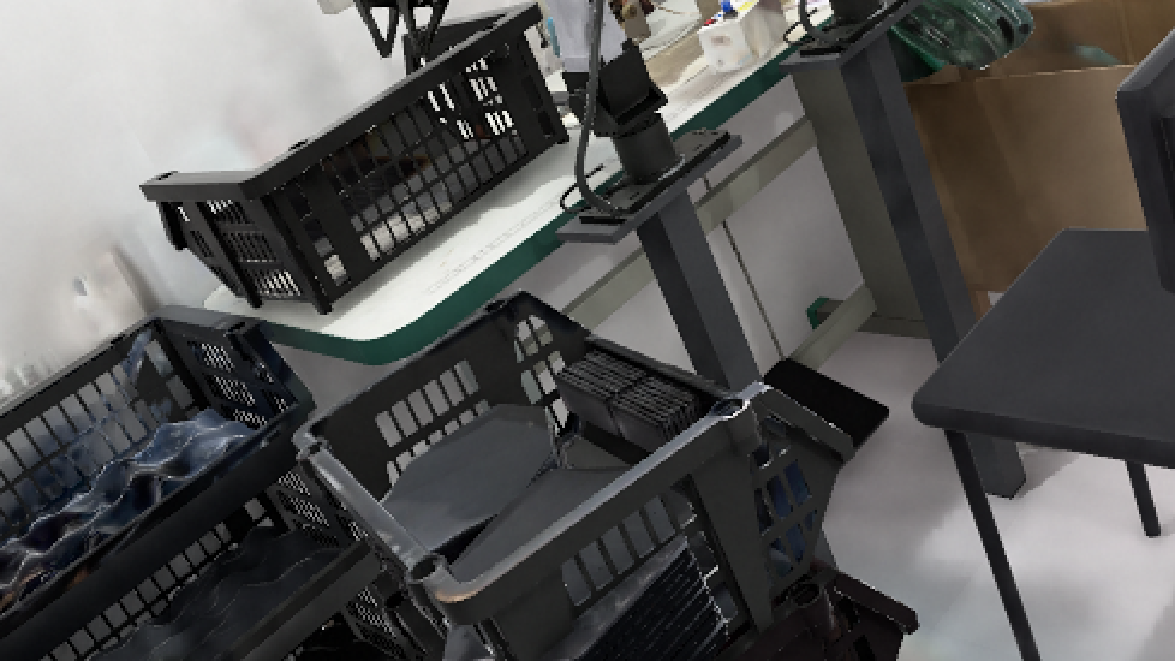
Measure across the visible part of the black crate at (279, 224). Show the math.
Actual size ~ 50.5 cm
Edges: (204, 266), (542, 72)
Apparent size = sqrt((542 - 204)**2 + (266 - 72)**2) = 390 px
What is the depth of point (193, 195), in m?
1.406
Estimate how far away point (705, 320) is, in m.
1.380
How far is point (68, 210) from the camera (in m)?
1.553
